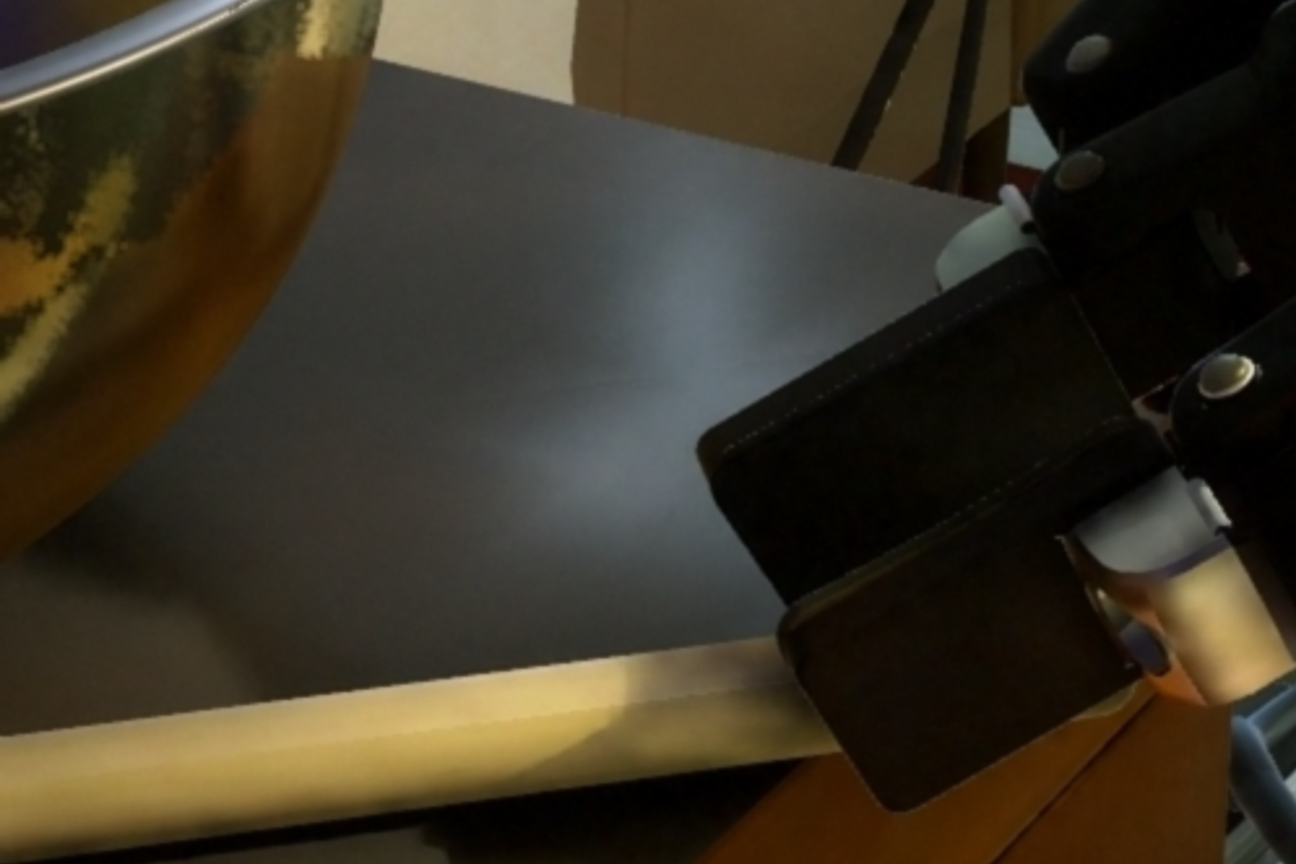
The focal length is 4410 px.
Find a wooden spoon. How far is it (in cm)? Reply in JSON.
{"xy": [191, 787], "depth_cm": 38.3}
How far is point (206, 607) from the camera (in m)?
0.426
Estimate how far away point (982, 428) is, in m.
0.406
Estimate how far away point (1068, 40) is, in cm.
42.0
